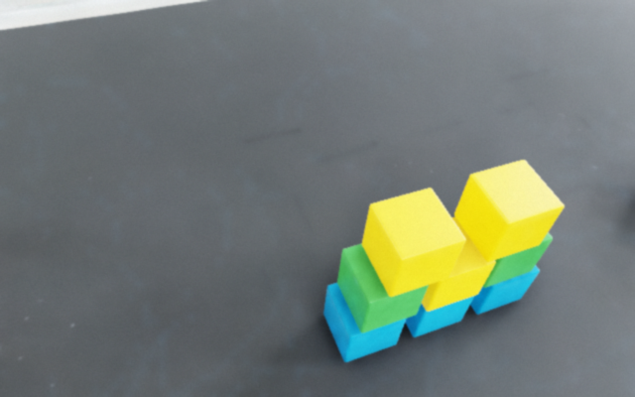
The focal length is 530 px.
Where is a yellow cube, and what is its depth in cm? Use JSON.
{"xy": [409, 253], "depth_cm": 20.8}
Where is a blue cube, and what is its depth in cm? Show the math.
Location: (351, 344)
Endpoints: (323, 313), (388, 347)
Size in the image = √((388 − 323)² + (347 − 313)²) = 73 px
Actual size ≈ 3.8 cm
Depth = focal length × actual size / size in the image = 530 × 3.8 / 73 = 27.6 cm
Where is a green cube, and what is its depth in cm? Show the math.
Location: (359, 279)
Endpoints: (338, 273), (408, 317)
Size in the image = √((408 − 338)² + (317 − 273)²) = 83 px
Actual size ≈ 3.9 cm
Depth = focal length × actual size / size in the image = 530 × 3.9 / 83 = 24.9 cm
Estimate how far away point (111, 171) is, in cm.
34.6
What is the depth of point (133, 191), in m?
0.337
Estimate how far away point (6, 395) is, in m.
0.252
